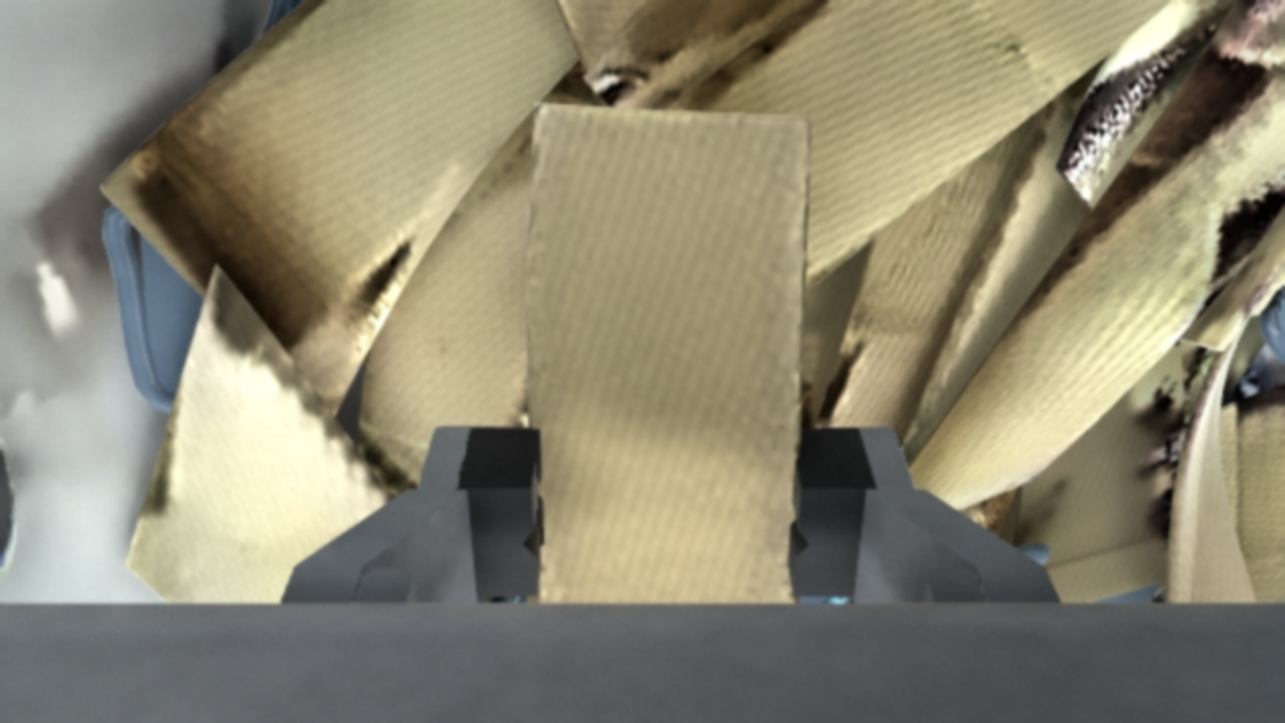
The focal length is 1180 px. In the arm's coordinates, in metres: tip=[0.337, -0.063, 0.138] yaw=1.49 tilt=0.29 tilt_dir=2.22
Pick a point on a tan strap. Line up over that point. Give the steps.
Tan strap: at (1049, 354)
Spot straight below the gripper: (594, 348)
Gap right in the image ≈ 0.075 m
Gap up in the image ≈ 0.003 m
Image right, in the arm's axes = (cos(yaw), sin(yaw)) = (cos(1.49), sin(1.49)) = (0.081, 0.997)
Image up, in the arm's axes = (-sin(yaw), cos(yaw)) = (-0.997, 0.081)
Move = gap right * image right + gap up * image up = 0.075 * (0.081, 0.997) + 0.003 * (-0.997, 0.081) = (0.003, 0.075) m
New position = tip + move = (0.337, -0.063) + (0.003, 0.075) = (0.340, 0.012) m
Distance to move = sqrt(0.003^2 + 0.075^2) = 0.075 m
Lined up before the move (within 0.02 m)? 0.075 >= 0.02, so no
